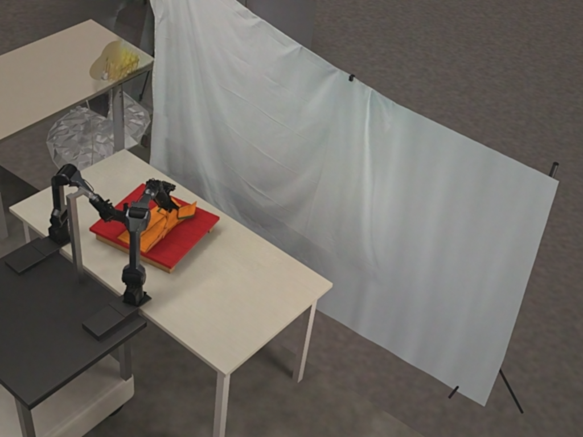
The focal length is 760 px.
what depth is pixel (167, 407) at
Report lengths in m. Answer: 3.90 meters
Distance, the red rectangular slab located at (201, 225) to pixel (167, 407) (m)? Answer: 0.97 meters
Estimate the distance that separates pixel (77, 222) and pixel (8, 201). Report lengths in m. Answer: 1.92 meters
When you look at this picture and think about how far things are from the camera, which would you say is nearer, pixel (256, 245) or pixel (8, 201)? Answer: Pixel (256, 245)
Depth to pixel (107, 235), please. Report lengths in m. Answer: 3.64 meters
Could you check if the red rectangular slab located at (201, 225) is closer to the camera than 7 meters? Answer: Yes
